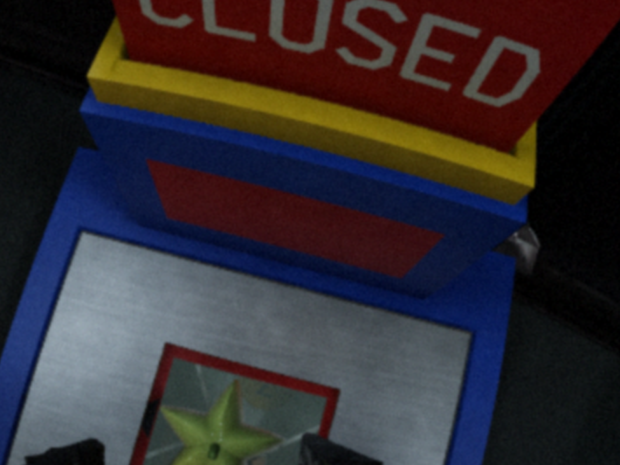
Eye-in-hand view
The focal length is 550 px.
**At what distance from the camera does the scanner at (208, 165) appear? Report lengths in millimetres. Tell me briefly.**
Close to 155mm.

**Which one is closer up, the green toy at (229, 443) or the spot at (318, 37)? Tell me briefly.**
The spot at (318, 37).

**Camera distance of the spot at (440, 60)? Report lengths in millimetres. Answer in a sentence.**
It's 111mm away.

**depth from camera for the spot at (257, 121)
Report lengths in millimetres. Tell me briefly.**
Roughly 135mm.

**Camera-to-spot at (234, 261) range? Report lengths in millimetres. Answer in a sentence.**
It's about 224mm away.

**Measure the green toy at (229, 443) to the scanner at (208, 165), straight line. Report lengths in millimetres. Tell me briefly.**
92mm

